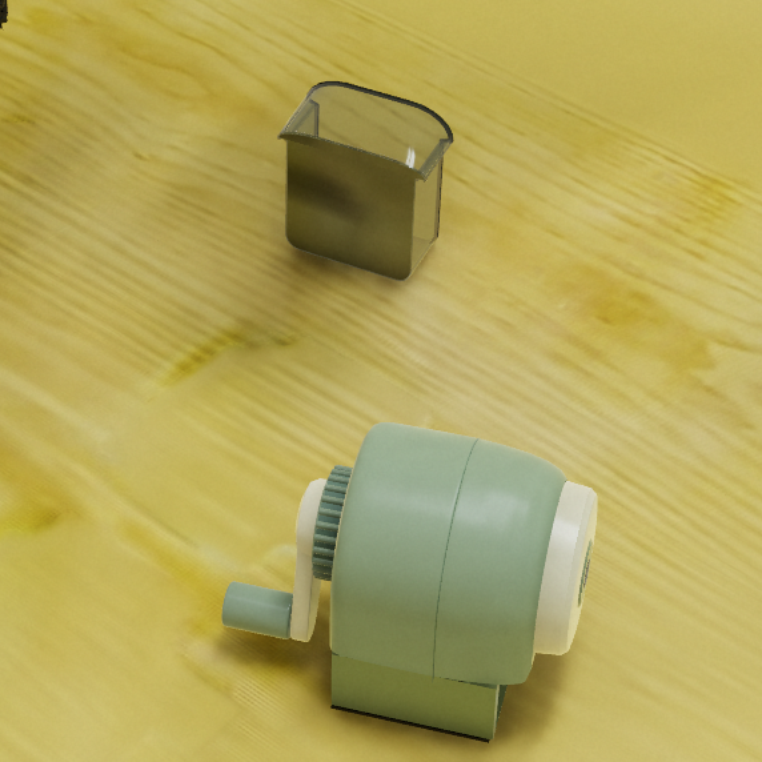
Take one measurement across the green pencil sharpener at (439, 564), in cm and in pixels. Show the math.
Actual size ≈ 9.5 cm
Opposite edges: (331, 704), (527, 451)
Apparent size = √((527 - 331)² + (704 - 451)²) = 320 px
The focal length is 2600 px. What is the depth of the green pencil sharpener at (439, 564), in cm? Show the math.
Distance = focal length × actual size / apparent size = 2600 × 9.5 / 320 = 77.2 cm
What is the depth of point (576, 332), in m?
0.88
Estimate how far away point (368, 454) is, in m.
0.72
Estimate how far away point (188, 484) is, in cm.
83.0
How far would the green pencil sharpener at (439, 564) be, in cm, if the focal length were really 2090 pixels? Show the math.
Distance = focal length × actual size / apparent size = 2090 × 9.5 / 320 = 62.0 cm
